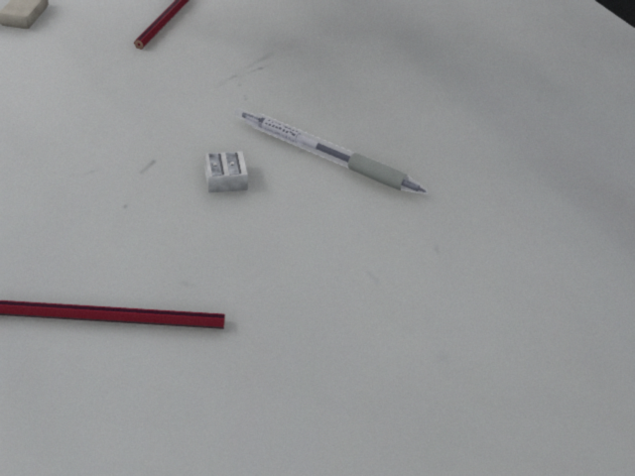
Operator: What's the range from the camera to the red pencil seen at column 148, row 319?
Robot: About 70.6cm.
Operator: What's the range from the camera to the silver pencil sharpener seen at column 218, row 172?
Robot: About 79.7cm.
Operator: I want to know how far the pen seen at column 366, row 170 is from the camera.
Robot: About 81.5cm.
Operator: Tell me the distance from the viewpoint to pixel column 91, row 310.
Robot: About 70.5cm.
